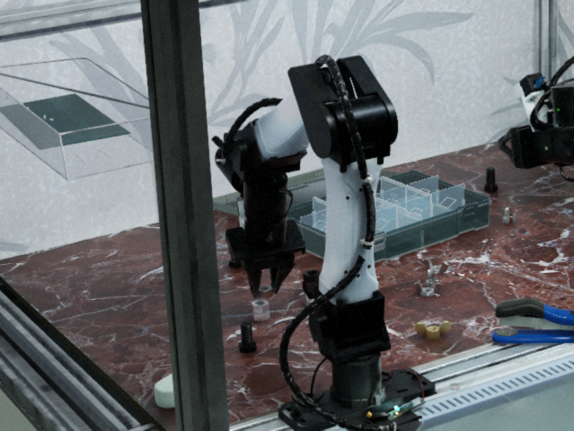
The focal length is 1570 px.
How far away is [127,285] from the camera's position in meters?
2.41

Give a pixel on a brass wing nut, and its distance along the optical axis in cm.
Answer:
[436,335], 217.9 cm

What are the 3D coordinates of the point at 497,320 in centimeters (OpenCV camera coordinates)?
(29.9, 14.9, 223.4)

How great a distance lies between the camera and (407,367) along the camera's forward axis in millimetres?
2077

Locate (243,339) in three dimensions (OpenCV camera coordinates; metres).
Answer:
(-0.059, 0.171, 2.167)

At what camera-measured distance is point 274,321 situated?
2.27 meters

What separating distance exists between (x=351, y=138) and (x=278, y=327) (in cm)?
49.4

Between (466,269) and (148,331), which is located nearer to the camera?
(148,331)

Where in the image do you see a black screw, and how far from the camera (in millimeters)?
(245, 333), 2162 millimeters

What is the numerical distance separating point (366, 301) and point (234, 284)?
0.48 m

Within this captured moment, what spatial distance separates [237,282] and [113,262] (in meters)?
0.23

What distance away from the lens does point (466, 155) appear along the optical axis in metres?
2.91

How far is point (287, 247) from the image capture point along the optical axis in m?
2.17

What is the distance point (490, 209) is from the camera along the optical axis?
264.6cm

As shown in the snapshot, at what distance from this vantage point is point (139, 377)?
211.5cm

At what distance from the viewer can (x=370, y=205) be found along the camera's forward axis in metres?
1.88

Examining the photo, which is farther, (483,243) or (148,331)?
(483,243)

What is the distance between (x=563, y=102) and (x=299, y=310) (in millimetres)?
542

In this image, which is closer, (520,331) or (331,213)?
(331,213)
